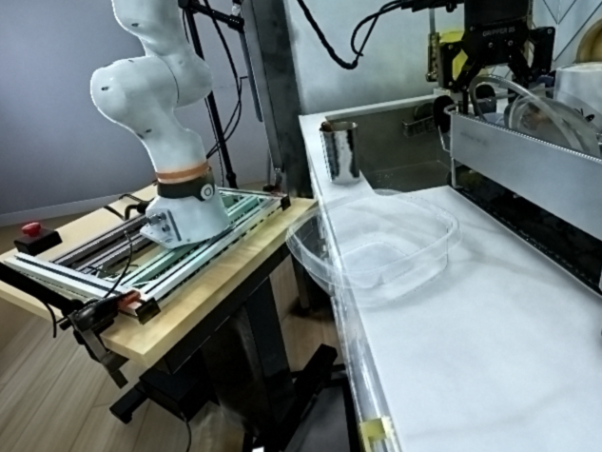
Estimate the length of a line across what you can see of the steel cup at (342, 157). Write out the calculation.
True size ~ 11.4 cm
Edge pixels: (337, 122), (347, 184)
Size in pixels = sqrt((347 - 337)**2 + (184 - 122)**2) = 63 px
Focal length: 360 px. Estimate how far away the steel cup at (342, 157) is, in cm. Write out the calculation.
Depth = focal length * true size / size in pixels = 360 * 11.4 / 63 = 65.1 cm
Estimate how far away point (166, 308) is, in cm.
69.5
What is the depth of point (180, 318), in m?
0.665
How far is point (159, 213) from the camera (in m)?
0.823
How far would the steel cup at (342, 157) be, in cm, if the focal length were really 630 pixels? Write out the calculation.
Depth = focal length * true size / size in pixels = 630 * 11.4 / 63 = 114.0 cm
